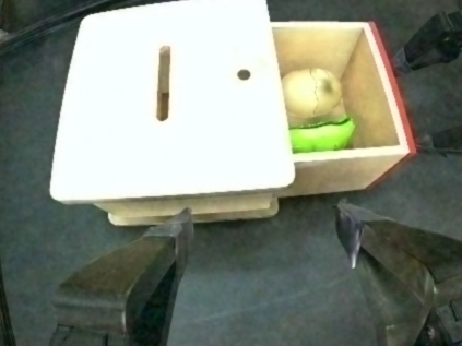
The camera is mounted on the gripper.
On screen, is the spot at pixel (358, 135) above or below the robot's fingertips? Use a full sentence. The spot at pixel (358, 135) appears above the robot's fingertips in the image.
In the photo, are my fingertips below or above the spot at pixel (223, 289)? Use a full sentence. In the photo, the fingertips are above the spot at pixel (223, 289).
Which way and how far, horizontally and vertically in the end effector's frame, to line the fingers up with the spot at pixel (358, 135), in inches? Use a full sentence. To line the gripper up with the spot at pixel (358, 135) in its own frame, it should move 3.7 inches right and 0.6 inches down.
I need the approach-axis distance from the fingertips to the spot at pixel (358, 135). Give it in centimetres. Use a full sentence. Moving straight along its axis, the tool tip reaches the level of the spot at pixel (358, 135) after 13.2 centimetres.
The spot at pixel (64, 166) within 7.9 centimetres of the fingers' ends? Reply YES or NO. NO.
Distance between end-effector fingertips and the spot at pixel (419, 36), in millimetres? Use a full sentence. Right now, the spot at pixel (419, 36) is 212 millimetres from the gripper tips.
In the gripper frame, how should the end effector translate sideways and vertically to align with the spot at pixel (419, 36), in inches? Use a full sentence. The alignment correction needed for the spot at pixel (419, 36) in the gripper's frame is 5.7 inches right and 2.9 inches up.
